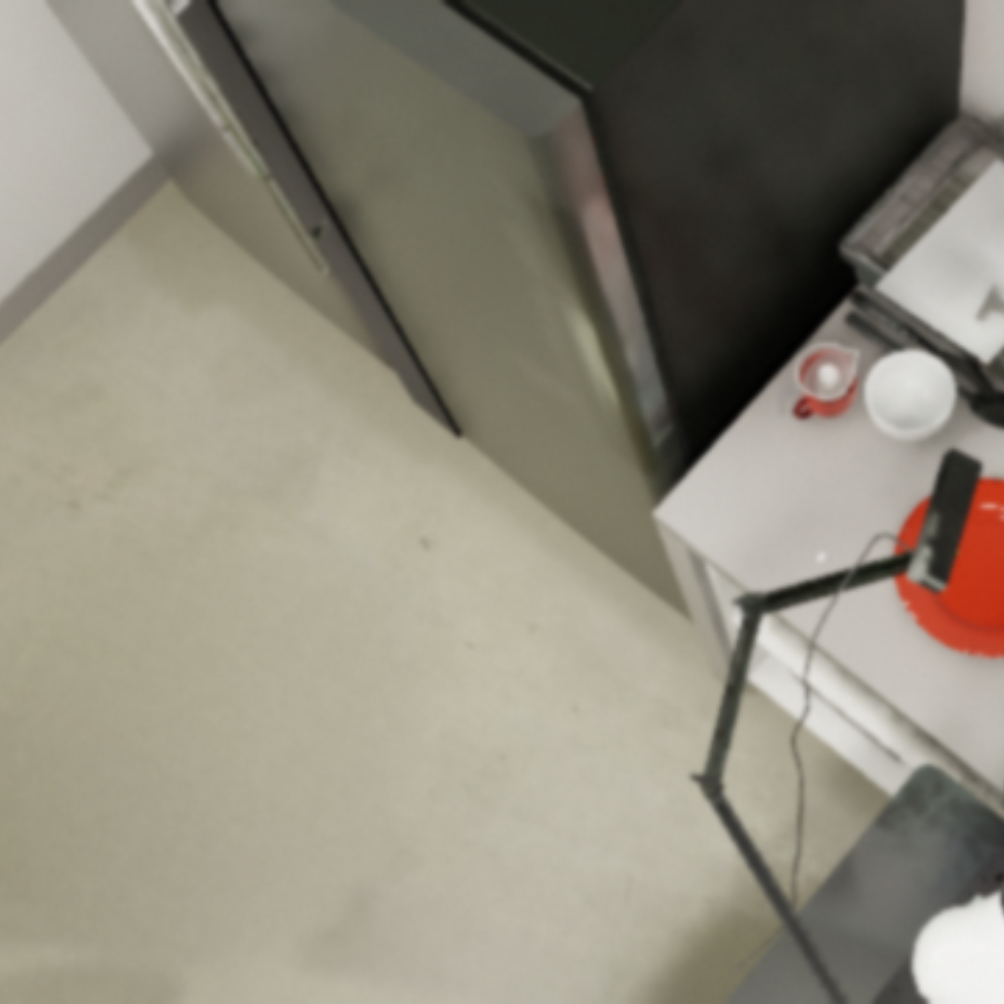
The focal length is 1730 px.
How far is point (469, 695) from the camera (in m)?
3.459
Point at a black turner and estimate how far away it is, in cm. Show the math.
Location: (980, 383)
Endpoints: (856, 293), (998, 393)
Size in pixels = √((998 - 856)² + (393 - 293)²) = 174 px
Physical size ≈ 26.7 cm
Distance = focal length × physical size / size in pixels = 1730 × 26.7 / 174 = 265.5 cm
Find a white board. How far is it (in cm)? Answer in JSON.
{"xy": [974, 227], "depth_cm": 256.2}
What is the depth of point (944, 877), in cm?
216.4
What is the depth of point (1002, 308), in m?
2.482
